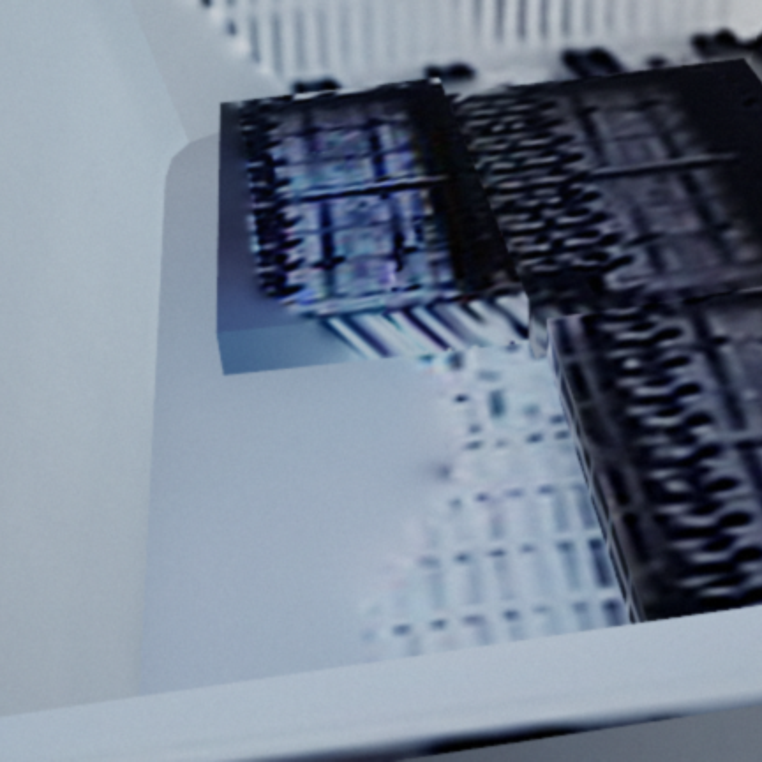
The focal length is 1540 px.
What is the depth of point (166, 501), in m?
0.381
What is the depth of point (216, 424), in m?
0.403
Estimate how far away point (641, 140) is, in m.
0.477
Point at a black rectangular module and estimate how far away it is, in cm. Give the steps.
Position in the image: (339, 177)
Edges: (217, 238), (491, 209)
Apparent size = sqrt((491 - 217)^2 + (238 - 209)^2) = 276 px
True size ≈ 8.0 cm
Distance from the camera = focal length * true size / apparent size = 1540 * 8.0 / 276 = 44.6 cm
